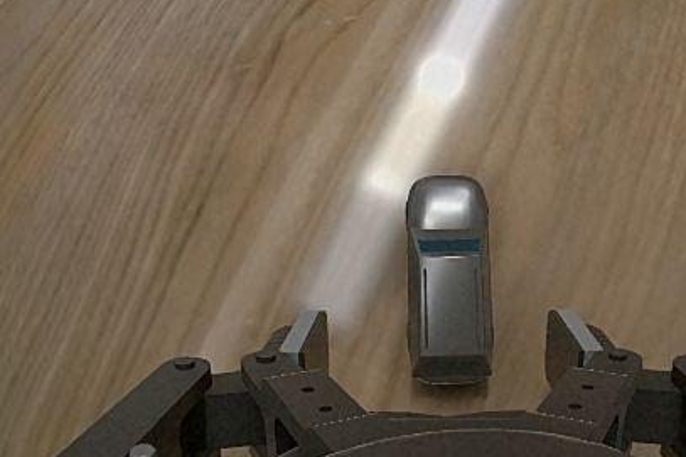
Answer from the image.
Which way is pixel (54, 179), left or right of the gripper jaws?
Left
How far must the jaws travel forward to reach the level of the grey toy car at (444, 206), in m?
0.044 meters
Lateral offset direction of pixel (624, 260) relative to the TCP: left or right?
Right
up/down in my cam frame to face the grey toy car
Up
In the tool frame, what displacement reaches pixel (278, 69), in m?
0.063 meters left, 0.085 meters up and 0.086 meters forward
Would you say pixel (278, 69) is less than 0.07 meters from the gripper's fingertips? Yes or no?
No
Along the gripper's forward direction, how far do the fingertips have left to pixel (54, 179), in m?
0.067 meters
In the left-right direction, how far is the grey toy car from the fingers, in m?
0.003 meters right
